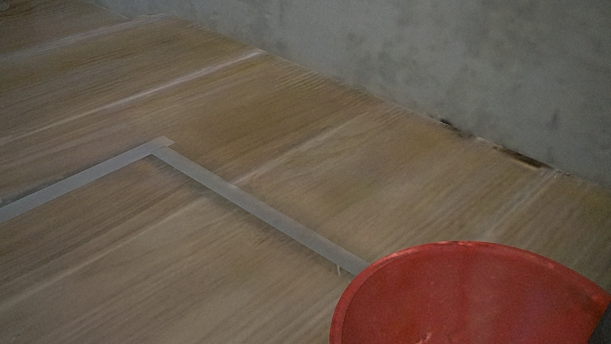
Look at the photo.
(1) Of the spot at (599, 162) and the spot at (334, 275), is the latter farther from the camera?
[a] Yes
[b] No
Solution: b
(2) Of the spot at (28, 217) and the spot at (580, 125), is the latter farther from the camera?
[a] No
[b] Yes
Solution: b
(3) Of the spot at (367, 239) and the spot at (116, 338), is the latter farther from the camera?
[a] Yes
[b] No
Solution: b
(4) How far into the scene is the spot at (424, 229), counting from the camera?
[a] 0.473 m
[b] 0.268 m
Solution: a
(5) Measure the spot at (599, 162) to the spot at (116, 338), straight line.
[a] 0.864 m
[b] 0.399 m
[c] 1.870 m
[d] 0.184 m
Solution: b
